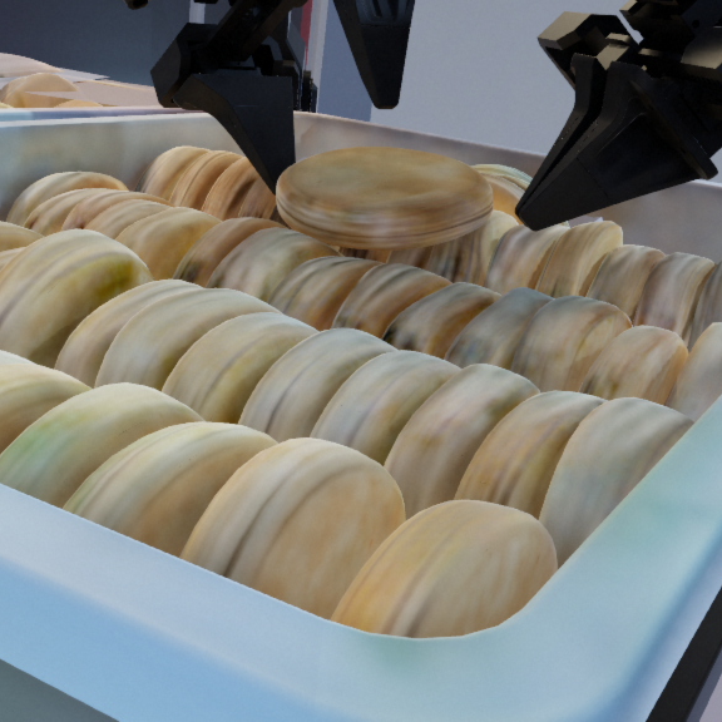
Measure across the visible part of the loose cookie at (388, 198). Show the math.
True size: about 9.9 cm
Opposite edges: (275, 198), (492, 198)
Size in the image = 492 - 275 = 217 px
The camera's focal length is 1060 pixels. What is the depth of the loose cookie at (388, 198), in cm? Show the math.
Distance from the camera = focal length * true size / size in the image = 1060 * 9.9 / 217 = 48.4 cm
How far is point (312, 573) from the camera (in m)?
0.21
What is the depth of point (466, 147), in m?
0.70
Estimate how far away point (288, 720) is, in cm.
11.6
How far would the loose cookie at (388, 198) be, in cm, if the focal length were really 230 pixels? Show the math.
Distance from the camera = focal length * true size / size in the image = 230 * 9.9 / 217 = 10.5 cm
